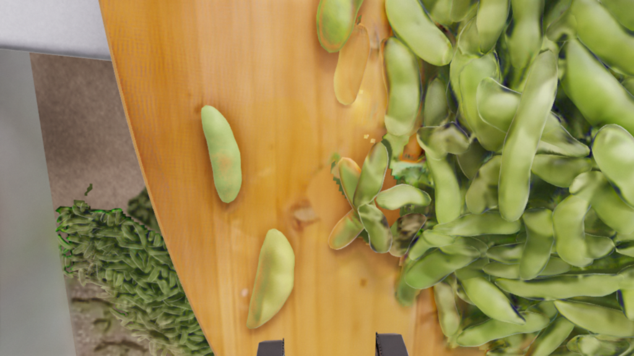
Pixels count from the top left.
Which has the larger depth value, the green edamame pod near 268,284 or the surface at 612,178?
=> My answer is the green edamame pod near 268,284.
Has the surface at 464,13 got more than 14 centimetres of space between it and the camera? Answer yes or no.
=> yes
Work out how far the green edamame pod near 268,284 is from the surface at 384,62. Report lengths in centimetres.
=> 11.3 centimetres or so.
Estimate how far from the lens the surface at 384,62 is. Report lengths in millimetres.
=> 200 millimetres, roughly.
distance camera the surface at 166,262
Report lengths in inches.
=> The depth is 40.6 inches.
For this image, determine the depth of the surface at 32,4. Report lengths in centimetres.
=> It's 65.5 centimetres away.
